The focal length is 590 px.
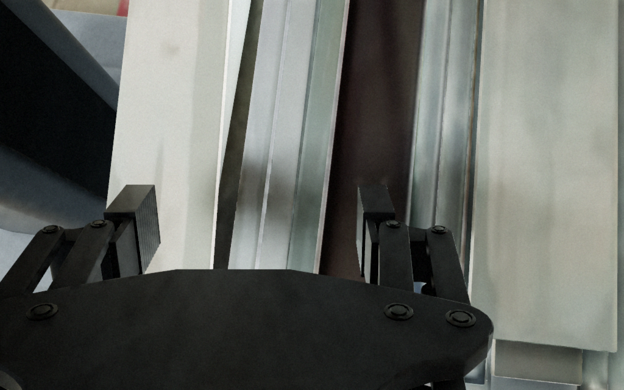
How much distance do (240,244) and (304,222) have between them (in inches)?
0.95

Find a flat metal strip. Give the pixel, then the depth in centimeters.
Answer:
(535, 108), 21.0 centimeters

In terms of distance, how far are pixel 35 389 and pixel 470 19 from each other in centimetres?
20.7

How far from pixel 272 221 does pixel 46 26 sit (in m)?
0.363

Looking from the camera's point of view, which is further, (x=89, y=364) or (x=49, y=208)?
(x=49, y=208)

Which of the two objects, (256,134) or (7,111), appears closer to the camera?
(256,134)

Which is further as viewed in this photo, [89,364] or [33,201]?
[33,201]

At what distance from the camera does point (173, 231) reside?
20.6 centimetres

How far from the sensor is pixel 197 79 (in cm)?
21.8

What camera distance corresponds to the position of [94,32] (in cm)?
81.6

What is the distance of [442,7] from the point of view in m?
0.236

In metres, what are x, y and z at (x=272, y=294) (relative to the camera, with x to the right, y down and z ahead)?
(-0.007, 0.018, 0.105)

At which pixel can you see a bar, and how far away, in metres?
(430, 152), 0.224 metres

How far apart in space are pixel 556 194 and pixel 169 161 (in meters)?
0.135

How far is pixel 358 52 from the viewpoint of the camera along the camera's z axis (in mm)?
236

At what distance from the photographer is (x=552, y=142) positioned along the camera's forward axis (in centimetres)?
20.7

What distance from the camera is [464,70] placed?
230mm

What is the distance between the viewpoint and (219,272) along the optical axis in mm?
113

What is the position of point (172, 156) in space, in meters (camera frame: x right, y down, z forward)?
(-0.050, -0.014, 0.212)
